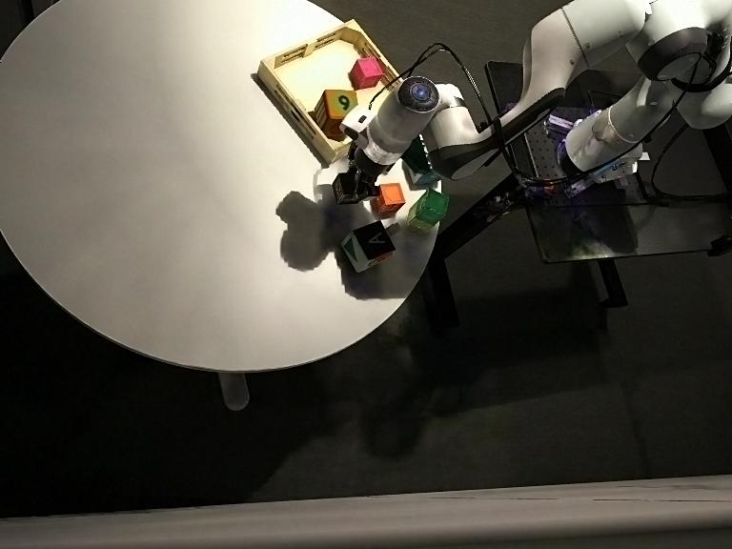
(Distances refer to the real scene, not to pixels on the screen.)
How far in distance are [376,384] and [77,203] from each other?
119.6 cm

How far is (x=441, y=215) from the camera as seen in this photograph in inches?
51.60

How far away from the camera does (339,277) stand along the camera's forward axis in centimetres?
127.9

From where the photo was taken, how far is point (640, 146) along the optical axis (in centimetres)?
150.2

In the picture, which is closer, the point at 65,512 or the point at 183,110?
the point at 183,110

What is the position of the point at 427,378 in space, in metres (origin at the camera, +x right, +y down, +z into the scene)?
(0.223, 0.379, 2.101)

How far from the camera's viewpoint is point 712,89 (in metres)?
1.167

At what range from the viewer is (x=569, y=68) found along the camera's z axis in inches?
37.99

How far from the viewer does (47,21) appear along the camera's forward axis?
1236 mm

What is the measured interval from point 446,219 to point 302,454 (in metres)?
1.093

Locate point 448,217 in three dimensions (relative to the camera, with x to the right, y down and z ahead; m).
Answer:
(0.339, -0.233, 2.381)

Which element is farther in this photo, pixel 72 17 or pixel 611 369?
pixel 611 369

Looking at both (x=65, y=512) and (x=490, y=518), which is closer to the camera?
(x=490, y=518)

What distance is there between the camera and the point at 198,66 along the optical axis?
133.2 cm

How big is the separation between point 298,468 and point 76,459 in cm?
64.0

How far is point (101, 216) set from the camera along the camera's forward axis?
44.80 inches

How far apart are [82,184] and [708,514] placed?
1.142 m
